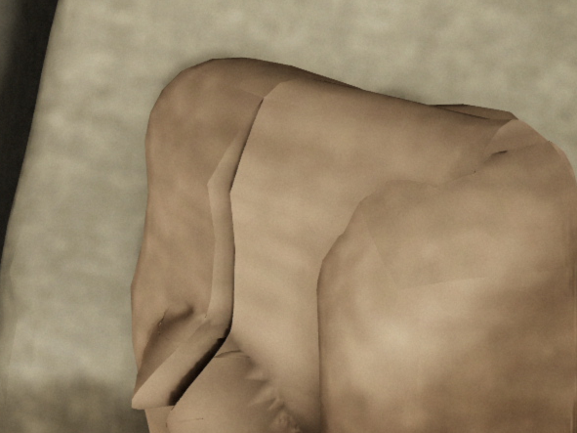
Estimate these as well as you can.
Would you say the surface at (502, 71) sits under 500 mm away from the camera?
Yep
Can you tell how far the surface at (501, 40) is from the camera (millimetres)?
229 mm
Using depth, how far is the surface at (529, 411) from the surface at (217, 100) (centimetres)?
6.5 cm
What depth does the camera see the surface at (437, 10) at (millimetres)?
235 mm
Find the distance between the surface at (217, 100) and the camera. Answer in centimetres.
16.8 cm
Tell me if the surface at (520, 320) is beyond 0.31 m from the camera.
Nope
